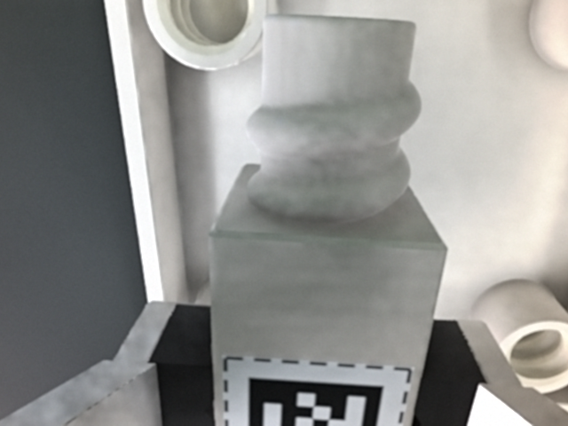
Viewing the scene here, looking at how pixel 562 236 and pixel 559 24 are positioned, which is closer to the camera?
pixel 559 24

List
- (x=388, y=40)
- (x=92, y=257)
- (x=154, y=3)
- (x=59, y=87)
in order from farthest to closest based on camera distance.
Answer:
(x=92, y=257) > (x=59, y=87) > (x=154, y=3) > (x=388, y=40)

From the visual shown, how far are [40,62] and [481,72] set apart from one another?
0.15 m

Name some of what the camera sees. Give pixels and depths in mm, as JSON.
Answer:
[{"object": "white threaded block", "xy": [362, 264], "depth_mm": 54}]

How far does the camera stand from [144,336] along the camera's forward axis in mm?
67

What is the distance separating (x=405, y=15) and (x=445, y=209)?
0.07 metres

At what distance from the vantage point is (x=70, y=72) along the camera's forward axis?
0.502 ft

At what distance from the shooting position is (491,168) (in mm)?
149

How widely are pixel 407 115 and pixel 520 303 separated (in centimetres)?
12.9

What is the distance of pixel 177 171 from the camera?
0.516ft

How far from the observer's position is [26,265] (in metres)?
0.19

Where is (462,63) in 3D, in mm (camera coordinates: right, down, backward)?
(57, -47, -136)

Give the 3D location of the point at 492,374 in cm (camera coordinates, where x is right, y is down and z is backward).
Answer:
(3.0, 2.3, -6.2)

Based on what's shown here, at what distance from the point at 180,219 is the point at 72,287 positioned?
6.5 centimetres

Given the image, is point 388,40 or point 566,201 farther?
point 566,201

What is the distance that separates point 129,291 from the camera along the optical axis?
0.616 ft

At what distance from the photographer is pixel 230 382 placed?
0.206ft

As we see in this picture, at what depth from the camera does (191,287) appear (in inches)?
6.96
